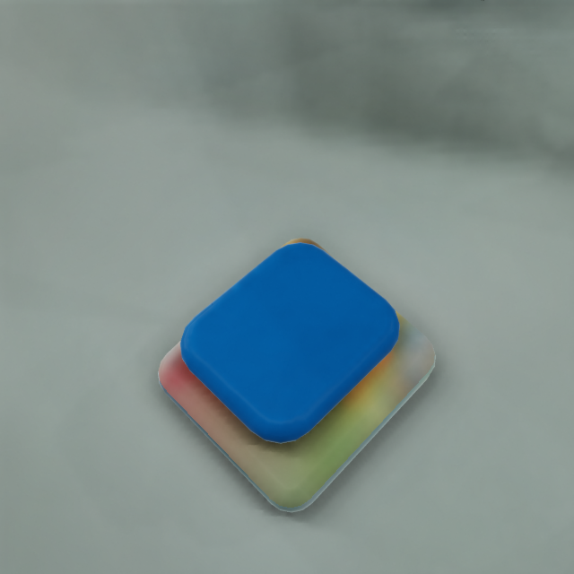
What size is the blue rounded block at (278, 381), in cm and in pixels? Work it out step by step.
Real span ≈ 11.4 cm
Opposite edges: (217, 448), (368, 285)
Apparent span = √((368 - 217)² + (448 - 285)²) = 222 px
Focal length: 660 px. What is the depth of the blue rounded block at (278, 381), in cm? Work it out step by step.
Depth = focal length · real span / apparent span = 660 · 11.4 / 222 = 33.9 cm
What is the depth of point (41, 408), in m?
0.376
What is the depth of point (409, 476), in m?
0.354
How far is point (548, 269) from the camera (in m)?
0.395
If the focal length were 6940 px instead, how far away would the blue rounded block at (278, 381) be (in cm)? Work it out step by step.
Depth = focal length · real span / apparent span = 6940 · 11.4 / 222 = 356.4 cm
